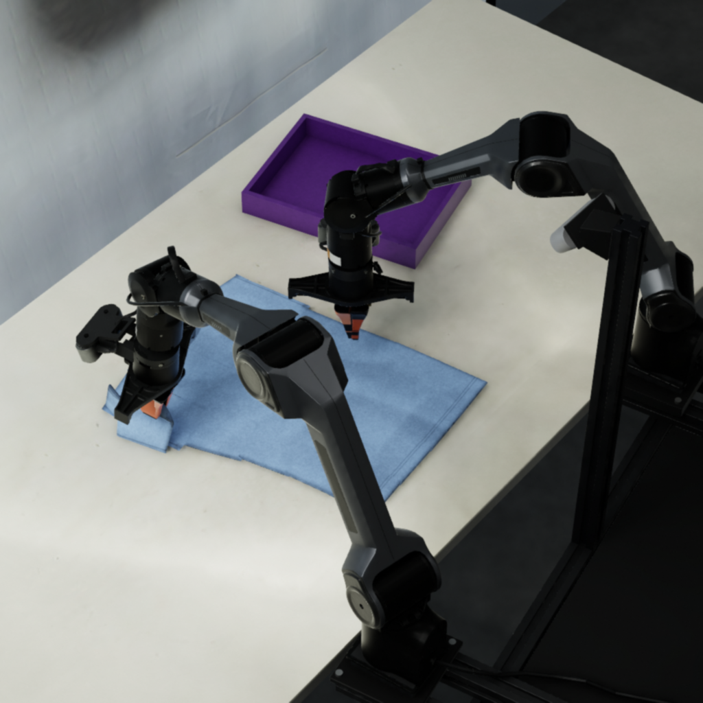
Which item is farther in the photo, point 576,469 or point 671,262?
point 576,469

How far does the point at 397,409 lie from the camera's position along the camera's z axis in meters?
2.59

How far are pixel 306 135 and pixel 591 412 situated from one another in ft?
2.87

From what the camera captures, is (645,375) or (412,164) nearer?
(412,164)

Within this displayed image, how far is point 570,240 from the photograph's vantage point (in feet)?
6.90

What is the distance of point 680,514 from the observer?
2492mm

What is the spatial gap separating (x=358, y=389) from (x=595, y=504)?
0.39 meters

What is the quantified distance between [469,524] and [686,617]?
11.55 inches

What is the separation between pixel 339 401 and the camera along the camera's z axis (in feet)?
6.92

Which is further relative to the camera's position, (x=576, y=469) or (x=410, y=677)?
(x=576, y=469)

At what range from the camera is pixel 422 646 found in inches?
86.66

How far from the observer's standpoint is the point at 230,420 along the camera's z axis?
2.58 meters

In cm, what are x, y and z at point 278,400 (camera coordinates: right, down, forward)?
(-7.9, 5.3, 211.0)

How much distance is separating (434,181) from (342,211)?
0.12 meters

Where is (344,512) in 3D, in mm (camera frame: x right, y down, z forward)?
(-7, 178, 2164)

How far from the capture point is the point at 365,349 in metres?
2.67

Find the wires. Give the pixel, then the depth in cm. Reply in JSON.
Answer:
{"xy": [614, 691], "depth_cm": 229.4}

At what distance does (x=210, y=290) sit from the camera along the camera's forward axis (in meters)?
2.25
